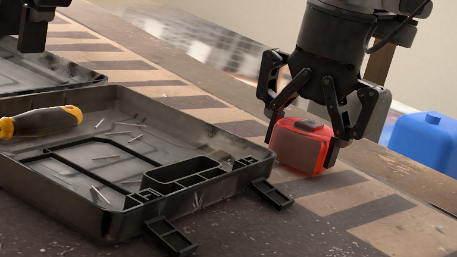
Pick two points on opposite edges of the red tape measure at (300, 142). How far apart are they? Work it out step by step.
Physical span ≈ 6.5 cm
Edges: (271, 135), (327, 150)
Apparent span = √((327 − 271)² + (150 − 135)²) = 58 px
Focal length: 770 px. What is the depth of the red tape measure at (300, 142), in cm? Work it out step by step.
Distance = focal length × physical span ÷ apparent span = 770 × 6.5 ÷ 58 = 86.3 cm
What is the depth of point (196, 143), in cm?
83.4
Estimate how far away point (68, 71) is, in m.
0.928
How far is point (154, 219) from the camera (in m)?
0.621
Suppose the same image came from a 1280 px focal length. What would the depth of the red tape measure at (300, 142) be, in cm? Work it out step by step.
Distance = focal length × physical span ÷ apparent span = 1280 × 6.5 ÷ 58 = 143.4 cm
